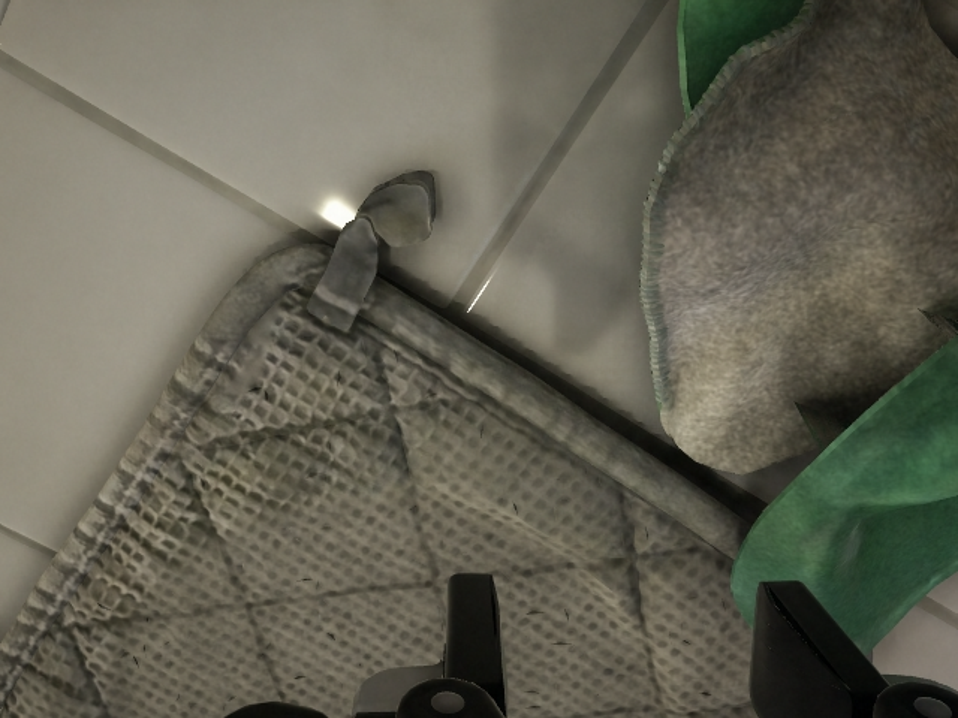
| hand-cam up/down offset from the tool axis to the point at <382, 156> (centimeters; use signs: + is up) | 7 |
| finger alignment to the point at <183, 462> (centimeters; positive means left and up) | 9, 0 |
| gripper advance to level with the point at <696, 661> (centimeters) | 7 |
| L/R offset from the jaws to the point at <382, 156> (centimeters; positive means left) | 4 |
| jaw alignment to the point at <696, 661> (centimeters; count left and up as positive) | -3, -5 |
